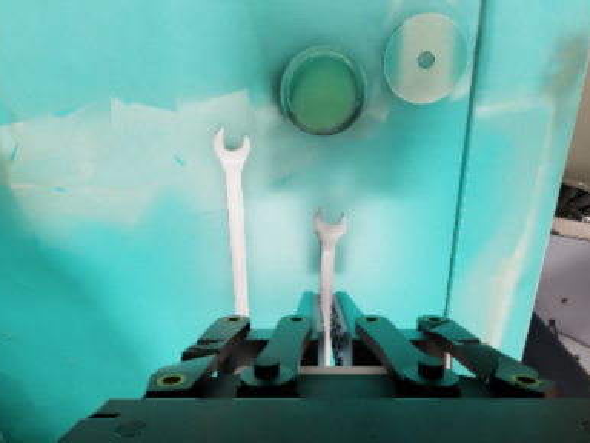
Input: In this image, is the small green cap narrower than 1.6 cm? Answer yes or no.
Output: no
Input: What's the z-distance of the pale washer from the camera? Round it.
Output: It's 19 cm away.
Input: Give me the range from the camera to the small green cap. Round it.
Output: 18 cm from the camera.
